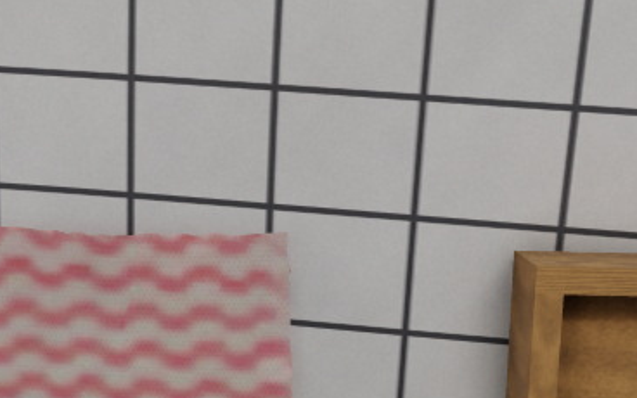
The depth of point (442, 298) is 171 millimetres.
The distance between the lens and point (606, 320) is 158 millimetres.
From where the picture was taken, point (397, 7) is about 166 millimetres away.
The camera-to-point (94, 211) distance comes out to 183 millimetres.
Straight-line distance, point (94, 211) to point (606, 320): 173 millimetres.
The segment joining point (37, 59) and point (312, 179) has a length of 99 millimetres.
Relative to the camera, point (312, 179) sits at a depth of 174 millimetres.
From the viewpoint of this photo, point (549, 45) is 162 millimetres away.
